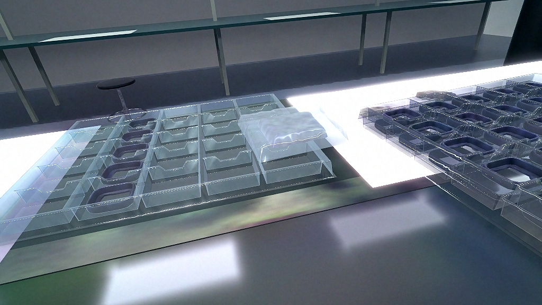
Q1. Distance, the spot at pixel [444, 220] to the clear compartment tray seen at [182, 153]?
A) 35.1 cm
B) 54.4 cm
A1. A

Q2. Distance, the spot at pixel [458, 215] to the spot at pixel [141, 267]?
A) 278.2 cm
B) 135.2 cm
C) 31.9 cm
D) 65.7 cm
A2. C

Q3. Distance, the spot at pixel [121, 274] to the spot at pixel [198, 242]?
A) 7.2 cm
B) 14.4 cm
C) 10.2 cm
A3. A

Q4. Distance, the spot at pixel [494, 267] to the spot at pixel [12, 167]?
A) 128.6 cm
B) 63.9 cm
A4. B

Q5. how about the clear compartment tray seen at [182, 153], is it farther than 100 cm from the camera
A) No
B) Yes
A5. A

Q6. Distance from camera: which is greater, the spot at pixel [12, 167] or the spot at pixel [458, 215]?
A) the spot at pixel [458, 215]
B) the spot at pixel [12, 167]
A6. B

